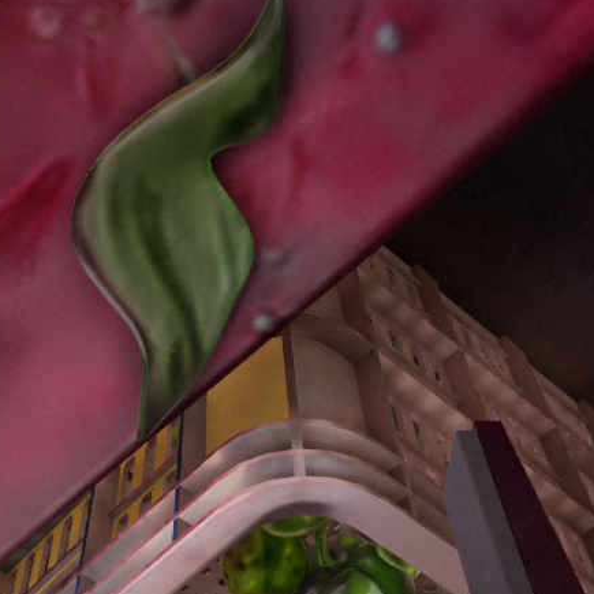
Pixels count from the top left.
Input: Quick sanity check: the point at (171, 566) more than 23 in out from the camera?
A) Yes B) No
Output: B)
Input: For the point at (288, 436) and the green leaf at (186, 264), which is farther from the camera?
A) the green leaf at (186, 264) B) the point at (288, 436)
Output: B)
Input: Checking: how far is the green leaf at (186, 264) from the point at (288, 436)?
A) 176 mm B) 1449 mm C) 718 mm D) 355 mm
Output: A)
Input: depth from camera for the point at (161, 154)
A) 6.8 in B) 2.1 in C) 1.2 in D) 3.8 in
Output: A)
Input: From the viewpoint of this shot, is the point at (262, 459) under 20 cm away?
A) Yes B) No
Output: B)
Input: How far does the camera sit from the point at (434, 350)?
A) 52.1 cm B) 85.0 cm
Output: A)
